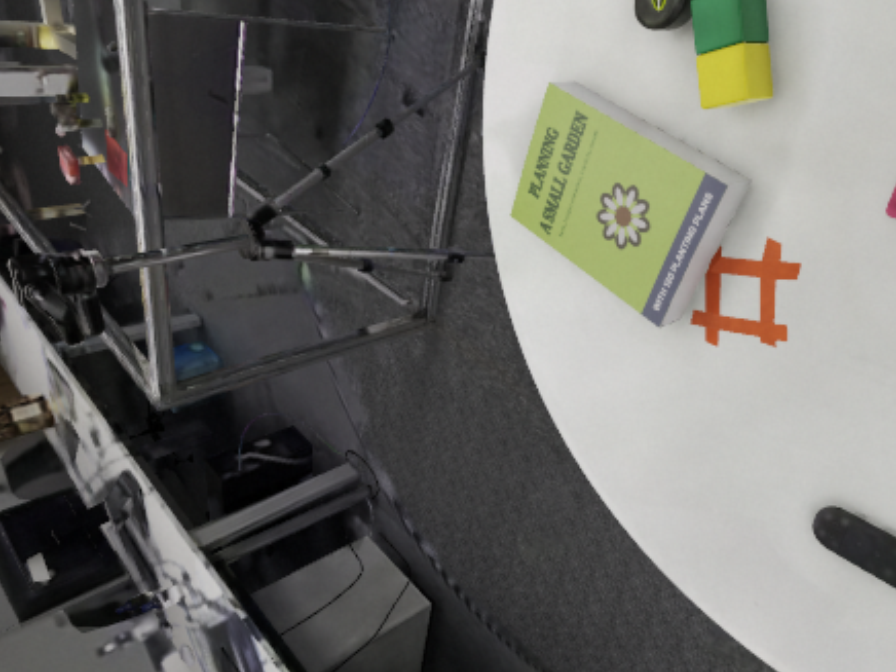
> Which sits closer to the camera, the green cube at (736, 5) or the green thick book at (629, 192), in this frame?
green cube
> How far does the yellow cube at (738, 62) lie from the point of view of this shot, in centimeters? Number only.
67.0
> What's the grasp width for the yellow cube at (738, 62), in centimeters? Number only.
6.6
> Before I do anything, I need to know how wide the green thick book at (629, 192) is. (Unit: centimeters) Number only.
18.1
